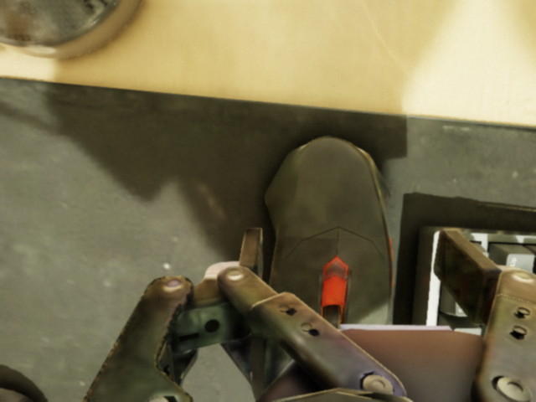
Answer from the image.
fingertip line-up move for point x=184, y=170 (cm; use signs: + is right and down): [-8.6, -2.0]
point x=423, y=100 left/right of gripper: right
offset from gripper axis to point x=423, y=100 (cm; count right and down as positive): [5.3, -5.8]
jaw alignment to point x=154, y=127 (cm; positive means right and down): [-10.4, -4.3]
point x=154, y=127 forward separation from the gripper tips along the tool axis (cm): 5.4
